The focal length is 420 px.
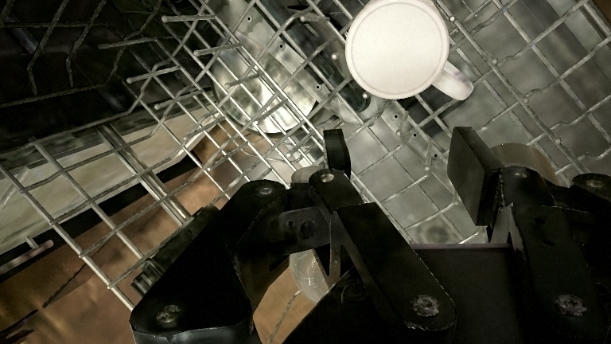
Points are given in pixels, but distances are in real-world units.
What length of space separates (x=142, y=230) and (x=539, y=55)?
1.354 metres

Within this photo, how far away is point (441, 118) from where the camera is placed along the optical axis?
0.824 m

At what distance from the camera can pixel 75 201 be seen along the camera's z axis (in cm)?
77.1

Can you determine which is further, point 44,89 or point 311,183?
point 44,89

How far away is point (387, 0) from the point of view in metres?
0.320

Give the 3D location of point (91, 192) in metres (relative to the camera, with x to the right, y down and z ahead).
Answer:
(-0.408, 0.039, 0.798)

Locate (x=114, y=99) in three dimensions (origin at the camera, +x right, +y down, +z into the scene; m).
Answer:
(-0.273, -0.103, 0.601)

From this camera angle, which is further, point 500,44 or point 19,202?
point 500,44

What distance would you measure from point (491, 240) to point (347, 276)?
59 millimetres

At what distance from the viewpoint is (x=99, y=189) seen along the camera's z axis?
82.0cm

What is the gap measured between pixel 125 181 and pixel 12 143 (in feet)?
0.378

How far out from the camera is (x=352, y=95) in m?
0.451

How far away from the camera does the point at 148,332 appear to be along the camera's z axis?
0.077 m

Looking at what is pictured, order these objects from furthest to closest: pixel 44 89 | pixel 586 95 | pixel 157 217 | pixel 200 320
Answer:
pixel 157 217, pixel 586 95, pixel 44 89, pixel 200 320

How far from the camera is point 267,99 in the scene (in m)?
0.674

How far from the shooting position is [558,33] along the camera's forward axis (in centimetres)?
71.0

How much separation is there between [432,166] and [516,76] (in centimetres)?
43.2
